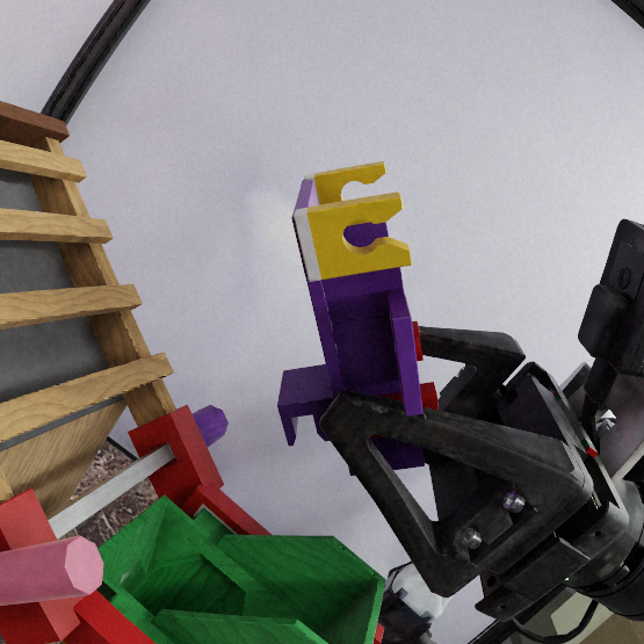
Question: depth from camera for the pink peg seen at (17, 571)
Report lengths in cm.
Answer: 10.0 centimeters

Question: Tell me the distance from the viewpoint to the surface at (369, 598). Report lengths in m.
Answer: 0.179 meters

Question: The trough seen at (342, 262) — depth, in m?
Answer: 0.150 meters

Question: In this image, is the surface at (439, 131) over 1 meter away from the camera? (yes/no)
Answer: no

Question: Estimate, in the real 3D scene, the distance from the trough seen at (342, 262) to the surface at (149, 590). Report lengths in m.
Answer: 0.152 meters

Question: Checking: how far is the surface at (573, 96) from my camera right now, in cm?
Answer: 68.3 centimeters

